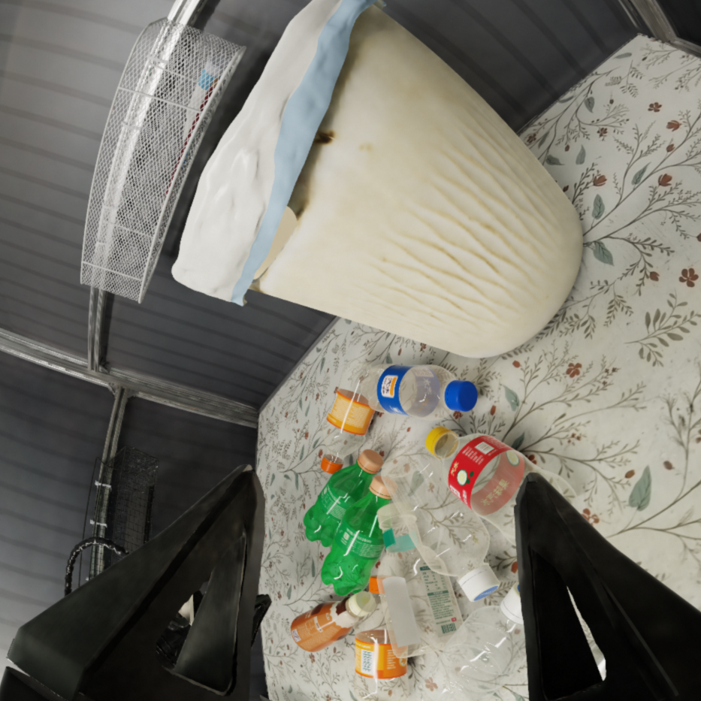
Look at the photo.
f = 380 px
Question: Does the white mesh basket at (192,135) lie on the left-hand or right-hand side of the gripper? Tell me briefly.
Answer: Left.

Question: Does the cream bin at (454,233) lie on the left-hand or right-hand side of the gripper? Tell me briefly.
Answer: Right.

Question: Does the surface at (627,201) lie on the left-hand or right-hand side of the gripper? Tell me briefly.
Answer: Right.

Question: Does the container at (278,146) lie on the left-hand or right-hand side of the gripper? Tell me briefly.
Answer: Left.

